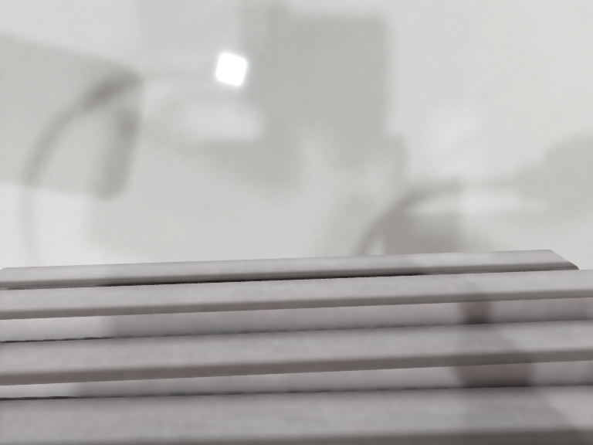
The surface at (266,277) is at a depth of 7.1 cm.
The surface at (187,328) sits 5.4 cm from the camera.
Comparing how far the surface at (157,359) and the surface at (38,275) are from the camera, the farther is the surface at (38,275).
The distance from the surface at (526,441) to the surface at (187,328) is 3.5 cm.
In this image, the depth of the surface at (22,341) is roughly 5.3 cm.
